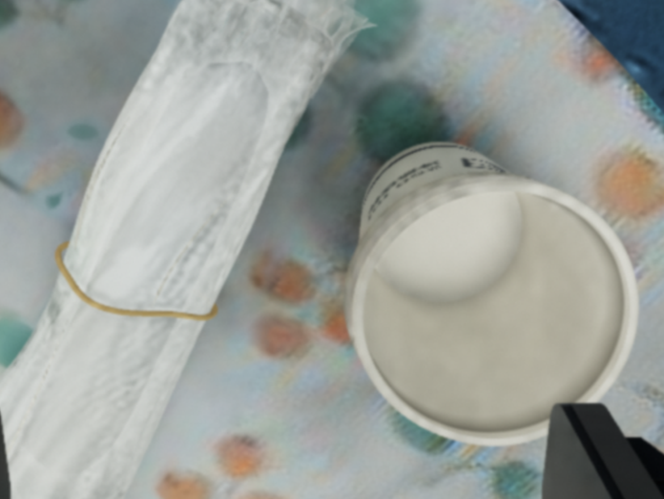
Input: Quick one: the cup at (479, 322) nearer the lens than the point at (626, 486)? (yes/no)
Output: no
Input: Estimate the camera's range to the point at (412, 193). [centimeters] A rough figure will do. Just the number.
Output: 23
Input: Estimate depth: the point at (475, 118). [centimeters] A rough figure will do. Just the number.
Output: 30
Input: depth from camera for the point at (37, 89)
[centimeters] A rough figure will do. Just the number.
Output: 29
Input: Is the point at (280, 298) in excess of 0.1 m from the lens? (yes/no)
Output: yes
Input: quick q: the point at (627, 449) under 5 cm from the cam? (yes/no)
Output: no
